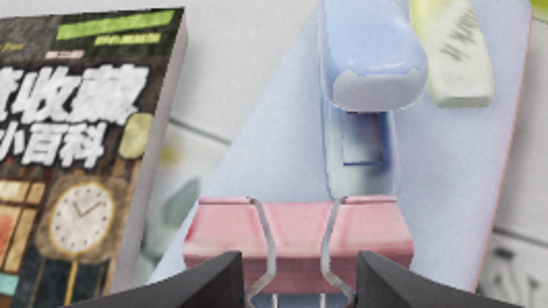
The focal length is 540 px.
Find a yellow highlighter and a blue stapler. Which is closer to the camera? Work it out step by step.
Yellow highlighter: pixel (464, 52), depth ~ 18.5 cm
Blue stapler: pixel (369, 52), depth ~ 12.4 cm
Comparison: 12.4 < 18.5
Closer: blue stapler
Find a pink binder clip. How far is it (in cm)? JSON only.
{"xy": [245, 226], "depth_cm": 13.1}
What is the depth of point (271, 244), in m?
0.116
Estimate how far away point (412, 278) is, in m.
0.073
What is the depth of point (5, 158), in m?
0.185
